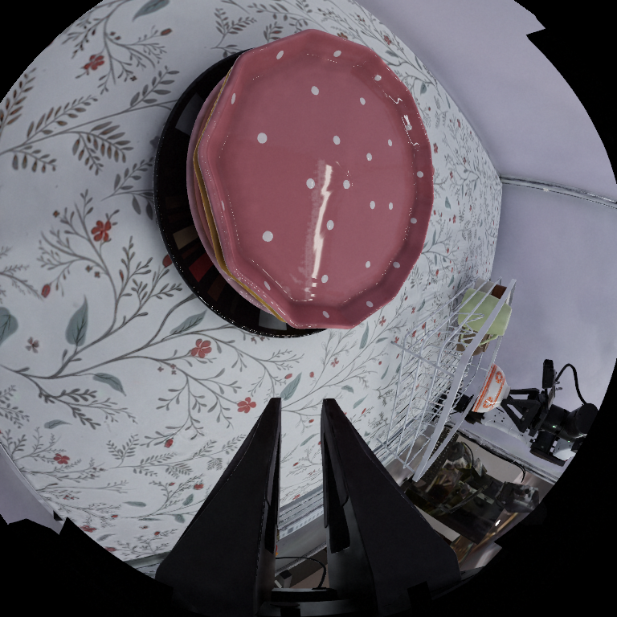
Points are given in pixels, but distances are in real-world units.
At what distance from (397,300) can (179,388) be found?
27.5 cm

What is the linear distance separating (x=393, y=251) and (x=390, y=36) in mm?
298

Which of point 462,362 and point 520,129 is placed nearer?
point 462,362

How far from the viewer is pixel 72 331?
0.110m

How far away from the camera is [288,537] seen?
1.240 ft

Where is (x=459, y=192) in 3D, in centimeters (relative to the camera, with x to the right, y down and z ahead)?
(28.1, -21.6, 38.3)

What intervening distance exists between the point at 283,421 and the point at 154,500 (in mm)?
169

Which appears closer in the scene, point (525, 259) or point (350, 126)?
point (350, 126)

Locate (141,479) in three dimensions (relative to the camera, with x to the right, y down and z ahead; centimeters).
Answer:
(-15.3, 15.6, 16.1)

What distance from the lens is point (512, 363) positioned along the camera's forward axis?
0.737 metres

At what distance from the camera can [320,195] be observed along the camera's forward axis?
139 millimetres

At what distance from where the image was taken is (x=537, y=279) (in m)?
0.639

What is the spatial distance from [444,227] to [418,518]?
425 mm

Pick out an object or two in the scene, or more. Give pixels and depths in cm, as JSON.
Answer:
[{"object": "white wire dish rack", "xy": [421, 470], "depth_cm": 34.5}, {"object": "red scalloped plate", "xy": [342, 183], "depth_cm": 14.6}]

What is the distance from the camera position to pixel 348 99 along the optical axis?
124mm

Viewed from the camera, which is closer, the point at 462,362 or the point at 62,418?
the point at 62,418

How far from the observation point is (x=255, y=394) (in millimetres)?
219

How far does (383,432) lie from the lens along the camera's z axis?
46.4 centimetres
